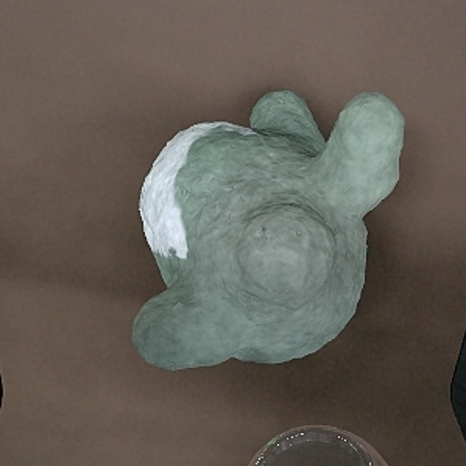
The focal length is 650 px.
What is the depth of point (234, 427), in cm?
29.1
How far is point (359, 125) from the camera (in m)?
0.17
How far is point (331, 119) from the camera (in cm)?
24.4
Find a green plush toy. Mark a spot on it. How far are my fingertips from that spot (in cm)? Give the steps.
Where the fingertips would meet: at (234, 314), depth ≈ 12.9 cm
Green plush toy: at (256, 198), depth ≈ 17.9 cm
Ahead = object depth - fingertip depth = 17.9 - 12.9 = 5.0 cm
Right of the fingertips ≈ 0.8 cm
Down from the fingertips ≈ -2.6 cm
Total distance = sqrt(ahead^2 + right^2 + down^2) = sqrt(5.0^2 + 0.8^2 + (-2.6)^2) = 5.7 cm
